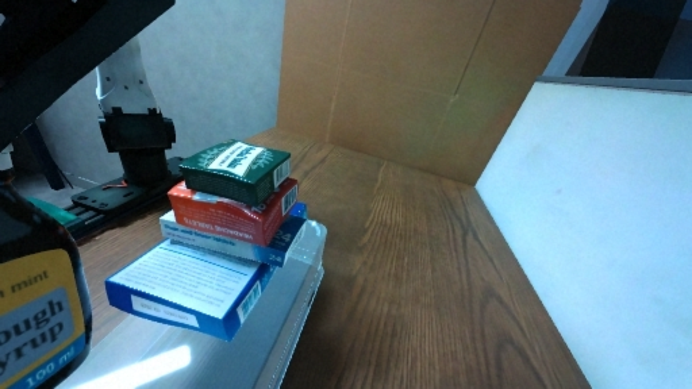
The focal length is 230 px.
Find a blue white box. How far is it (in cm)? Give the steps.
Position in the image: (145, 285)
Edges: (123, 268), (255, 304)
Apparent size = sqrt((255 - 123)**2 + (304 - 268)**2) = 137 px
Actual size ~ 10.8 cm
Distance from the camera = focal length * actual size / apparent size = 230 * 10.8 / 137 = 18.1 cm
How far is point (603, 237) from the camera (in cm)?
36.4
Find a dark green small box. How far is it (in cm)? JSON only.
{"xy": [258, 173], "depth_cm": 17.9}
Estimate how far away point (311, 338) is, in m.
0.292
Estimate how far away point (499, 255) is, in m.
0.529
